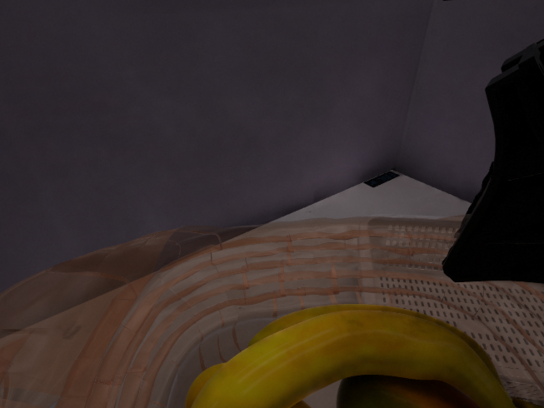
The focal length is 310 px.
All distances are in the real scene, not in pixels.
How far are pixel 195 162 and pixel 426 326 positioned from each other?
18.21 inches

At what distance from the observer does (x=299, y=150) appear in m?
0.69

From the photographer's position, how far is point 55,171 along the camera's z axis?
1.431ft

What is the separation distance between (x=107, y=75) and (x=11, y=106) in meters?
0.12

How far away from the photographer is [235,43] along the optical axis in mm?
504

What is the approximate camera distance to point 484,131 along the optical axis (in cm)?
72.9

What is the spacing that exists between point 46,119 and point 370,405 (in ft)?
1.58

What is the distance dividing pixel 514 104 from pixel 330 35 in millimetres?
539

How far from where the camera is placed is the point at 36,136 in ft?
1.33

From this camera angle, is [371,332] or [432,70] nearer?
[371,332]

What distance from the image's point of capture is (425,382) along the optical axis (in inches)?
7.63

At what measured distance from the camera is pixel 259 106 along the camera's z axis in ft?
1.90

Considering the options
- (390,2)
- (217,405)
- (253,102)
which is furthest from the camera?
(390,2)

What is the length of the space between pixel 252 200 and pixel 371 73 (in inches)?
15.40

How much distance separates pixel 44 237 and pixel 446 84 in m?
0.90

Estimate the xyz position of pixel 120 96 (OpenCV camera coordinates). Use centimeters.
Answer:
(-21.7, -15.3, 44.3)

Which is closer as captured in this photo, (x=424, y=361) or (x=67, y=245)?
(x=424, y=361)

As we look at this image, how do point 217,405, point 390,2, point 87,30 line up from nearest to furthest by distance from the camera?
point 217,405 < point 87,30 < point 390,2

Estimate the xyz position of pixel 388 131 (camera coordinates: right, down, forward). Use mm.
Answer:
(314, -195, 843)

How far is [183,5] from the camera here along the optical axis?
0.44 meters

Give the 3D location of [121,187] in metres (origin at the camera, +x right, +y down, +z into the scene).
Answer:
(-0.246, -0.026, 0.498)

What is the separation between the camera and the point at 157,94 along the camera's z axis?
470 millimetres
